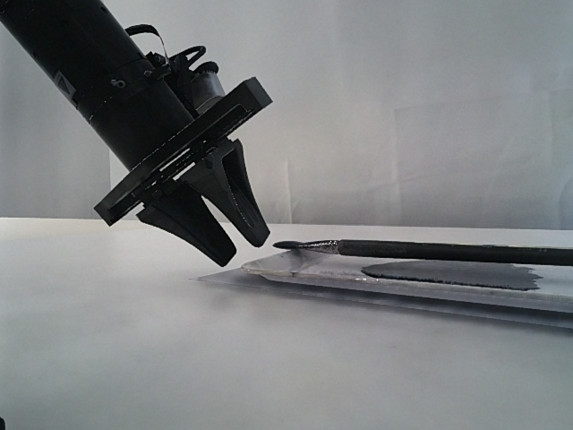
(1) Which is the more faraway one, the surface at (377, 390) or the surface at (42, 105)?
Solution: The surface at (42, 105)
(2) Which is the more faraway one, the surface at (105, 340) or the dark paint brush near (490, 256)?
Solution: The dark paint brush near (490, 256)
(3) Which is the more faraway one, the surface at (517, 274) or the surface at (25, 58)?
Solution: The surface at (25, 58)
